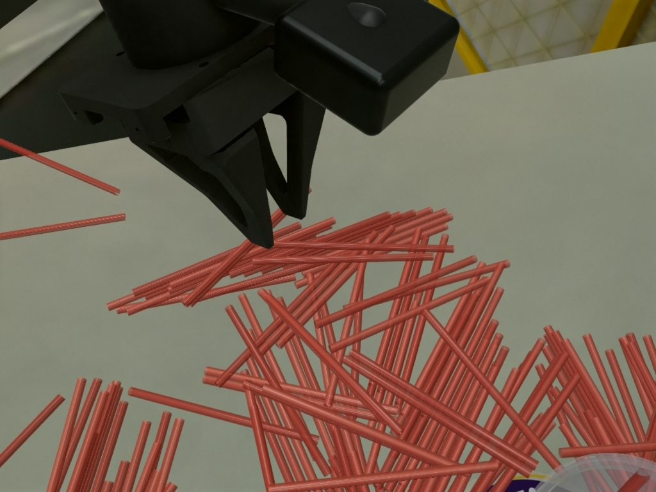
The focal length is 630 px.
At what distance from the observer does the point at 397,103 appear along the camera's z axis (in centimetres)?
18.4

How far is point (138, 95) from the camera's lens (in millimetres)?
218

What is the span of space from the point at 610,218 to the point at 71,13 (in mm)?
1750

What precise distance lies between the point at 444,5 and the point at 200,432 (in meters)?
1.708

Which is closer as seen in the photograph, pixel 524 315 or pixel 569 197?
pixel 524 315

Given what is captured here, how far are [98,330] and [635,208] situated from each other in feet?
1.355

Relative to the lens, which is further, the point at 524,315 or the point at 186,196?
the point at 186,196

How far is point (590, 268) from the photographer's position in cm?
46.6

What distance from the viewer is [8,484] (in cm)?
37.4

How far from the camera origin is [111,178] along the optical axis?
1.656 ft

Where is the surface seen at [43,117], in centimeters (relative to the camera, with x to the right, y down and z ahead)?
(-71.1, -32.1, 158.1)

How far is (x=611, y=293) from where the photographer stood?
455 millimetres

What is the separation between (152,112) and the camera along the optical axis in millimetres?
209

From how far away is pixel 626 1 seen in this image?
3.542 feet

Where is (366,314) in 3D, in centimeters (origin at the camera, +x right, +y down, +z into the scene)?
(2.7, 4.8, 44.1)

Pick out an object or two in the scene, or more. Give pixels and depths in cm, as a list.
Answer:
- red straws (202, 288): 41.4 cm

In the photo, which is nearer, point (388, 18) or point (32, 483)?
point (388, 18)

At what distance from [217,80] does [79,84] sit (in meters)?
0.060
